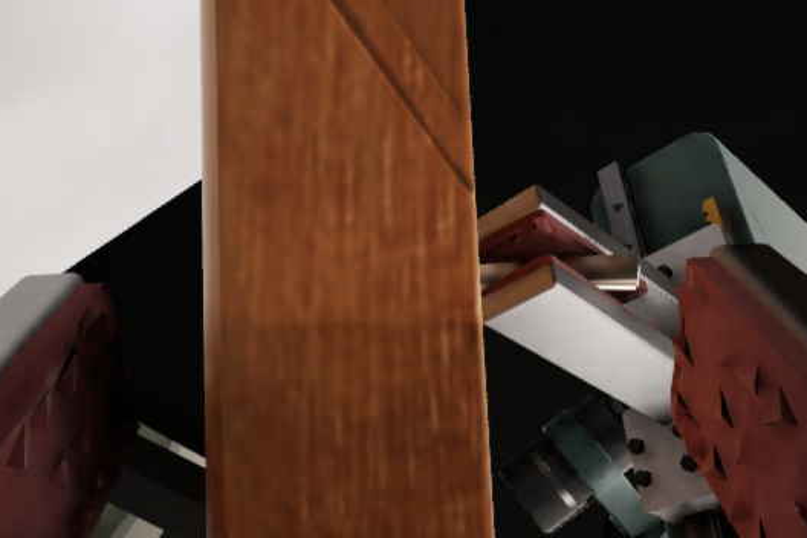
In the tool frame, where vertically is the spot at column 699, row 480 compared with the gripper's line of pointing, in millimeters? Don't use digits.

down by seventy-nine millimetres

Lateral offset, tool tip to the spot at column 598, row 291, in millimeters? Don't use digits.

right by thirty-nine millimetres

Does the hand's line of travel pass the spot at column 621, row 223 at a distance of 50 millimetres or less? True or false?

false

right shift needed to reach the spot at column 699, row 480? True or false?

true

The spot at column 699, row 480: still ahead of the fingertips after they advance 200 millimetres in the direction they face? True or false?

false

